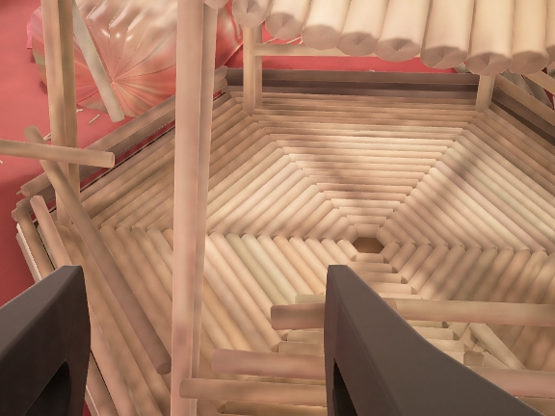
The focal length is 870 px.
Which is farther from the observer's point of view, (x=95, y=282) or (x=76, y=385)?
(x=95, y=282)

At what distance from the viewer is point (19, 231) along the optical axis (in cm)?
29.0

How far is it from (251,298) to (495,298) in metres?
0.075

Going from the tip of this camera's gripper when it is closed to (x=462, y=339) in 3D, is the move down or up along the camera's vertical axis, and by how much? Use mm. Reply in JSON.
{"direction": "down", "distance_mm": 25}

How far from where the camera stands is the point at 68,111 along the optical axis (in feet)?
0.883

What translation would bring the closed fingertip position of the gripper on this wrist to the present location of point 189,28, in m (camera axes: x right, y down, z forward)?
(-0.005, -0.045, 0.024)

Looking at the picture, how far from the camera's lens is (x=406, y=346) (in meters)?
0.091

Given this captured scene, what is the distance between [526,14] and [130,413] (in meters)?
0.141

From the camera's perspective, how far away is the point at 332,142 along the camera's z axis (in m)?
0.339

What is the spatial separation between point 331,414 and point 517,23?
0.191 ft

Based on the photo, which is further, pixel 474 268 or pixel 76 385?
pixel 474 268

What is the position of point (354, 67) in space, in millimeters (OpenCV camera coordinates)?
(36, -66, 408)

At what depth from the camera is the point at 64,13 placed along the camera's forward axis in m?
0.249

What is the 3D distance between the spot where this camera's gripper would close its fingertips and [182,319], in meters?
0.061

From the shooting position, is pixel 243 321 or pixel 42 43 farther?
pixel 42 43

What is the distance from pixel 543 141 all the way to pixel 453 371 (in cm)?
27.5

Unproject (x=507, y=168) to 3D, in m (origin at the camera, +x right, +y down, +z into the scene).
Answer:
(0.086, -0.015, 0.326)

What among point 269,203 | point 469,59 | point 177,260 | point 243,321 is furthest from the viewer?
point 269,203

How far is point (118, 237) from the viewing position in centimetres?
28.8

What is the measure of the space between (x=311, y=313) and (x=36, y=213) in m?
0.154

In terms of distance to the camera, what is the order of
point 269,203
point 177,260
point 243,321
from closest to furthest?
1. point 177,260
2. point 243,321
3. point 269,203

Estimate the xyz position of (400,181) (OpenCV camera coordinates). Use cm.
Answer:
(4.5, -1.0, 31.7)

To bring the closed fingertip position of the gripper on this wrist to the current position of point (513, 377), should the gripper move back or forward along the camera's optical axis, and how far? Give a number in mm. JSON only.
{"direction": "forward", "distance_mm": 25}

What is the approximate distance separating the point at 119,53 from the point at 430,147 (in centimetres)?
13.6

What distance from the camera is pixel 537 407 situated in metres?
0.191

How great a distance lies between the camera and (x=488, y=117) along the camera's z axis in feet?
1.172

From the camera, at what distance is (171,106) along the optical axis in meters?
0.336
